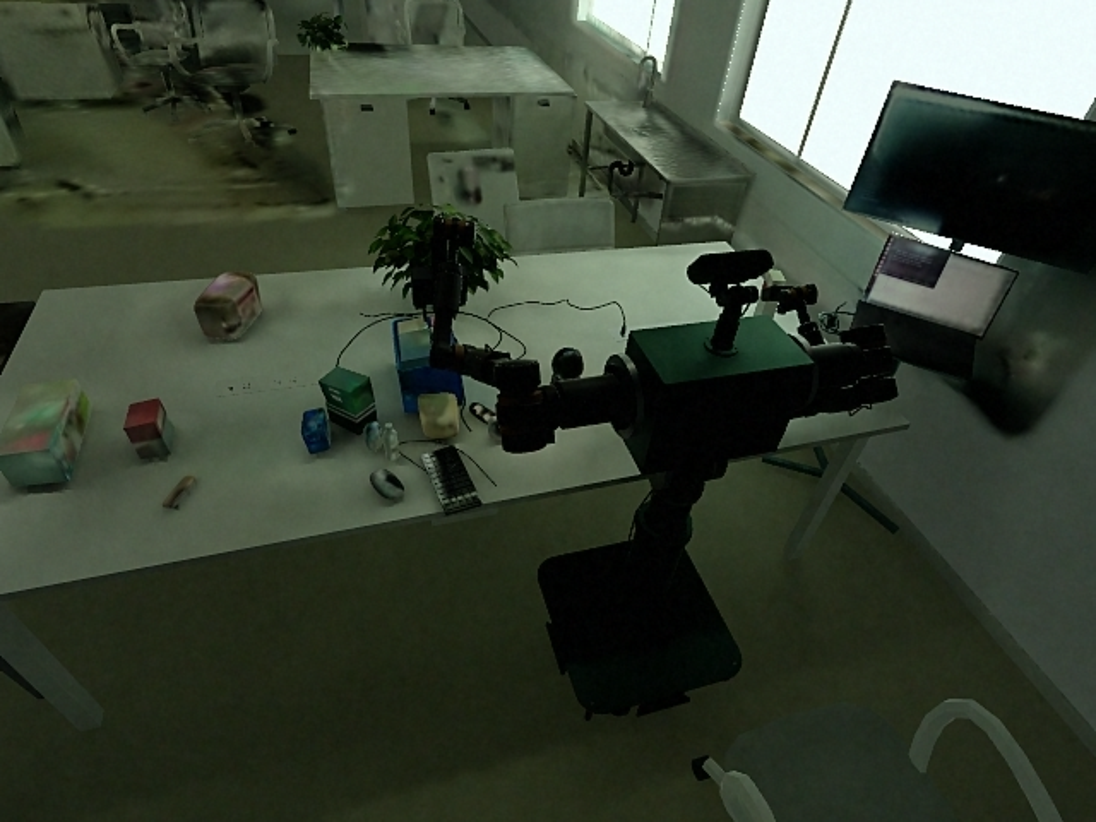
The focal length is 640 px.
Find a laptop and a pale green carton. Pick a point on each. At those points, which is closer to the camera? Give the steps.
Laptop: at (947, 309), depth ≈ 200.6 cm
Pale green carton: at (62, 411), depth ≈ 152.6 cm
Comparison: 152.6 < 200.6
Closer to the camera: pale green carton
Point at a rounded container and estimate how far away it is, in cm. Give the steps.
Position in the image: (221, 319)
Opposite edges: (193, 305), (262, 305)
Span in pixels = 262 - 193 = 69 px
True span ≈ 20.4 cm
Depth = focal length * true span / span in pixels = 640 * 20.4 / 69 = 189.2 cm
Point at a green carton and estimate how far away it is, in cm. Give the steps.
Position in the image: (341, 394)
Opposite edges: (320, 378), (374, 401)
Span in pixels = sqrt((374 - 320)^2 + (401 - 378)^2) = 59 px
True span ≈ 14.5 cm
Depth = focal length * true span / span in pixels = 640 * 14.5 / 59 = 157.3 cm
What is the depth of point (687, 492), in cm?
144.9
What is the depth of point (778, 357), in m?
1.221
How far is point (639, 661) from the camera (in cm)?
178.3
